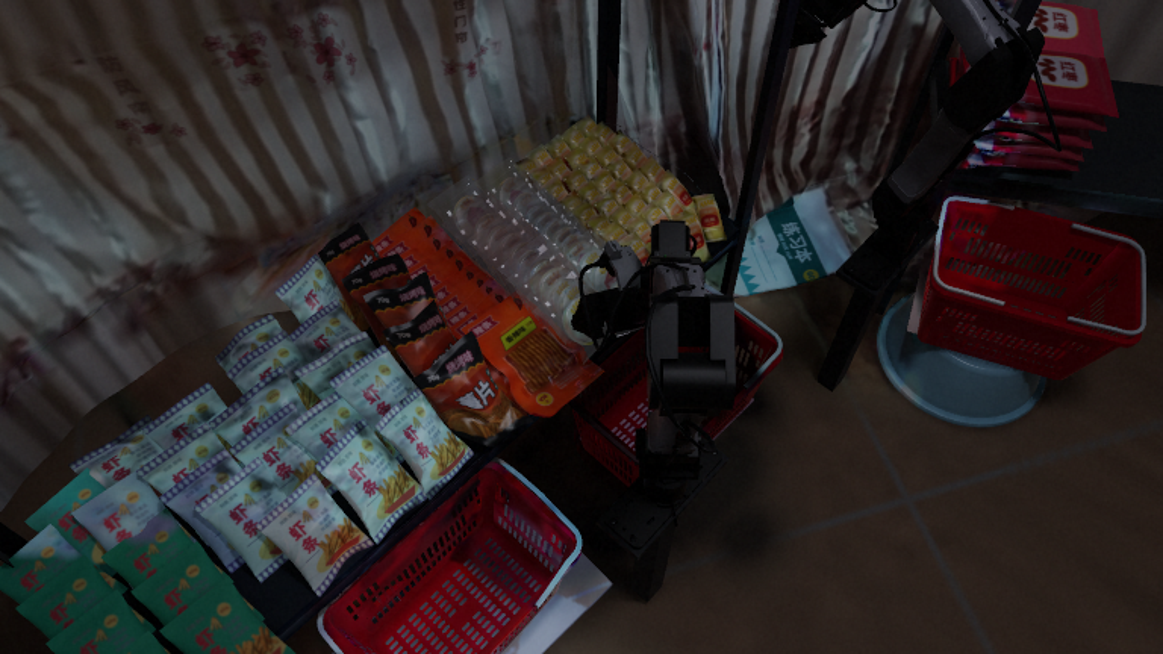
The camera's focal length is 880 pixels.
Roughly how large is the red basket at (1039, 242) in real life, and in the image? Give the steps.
Actual size ≈ 38.5 cm
Edge pixels: (929, 265), (1146, 321)
Size in the image = √((1146 − 929)² + (321 − 265)²) = 224 px
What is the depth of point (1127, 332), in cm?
155.5
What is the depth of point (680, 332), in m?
0.978
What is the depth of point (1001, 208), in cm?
172.8
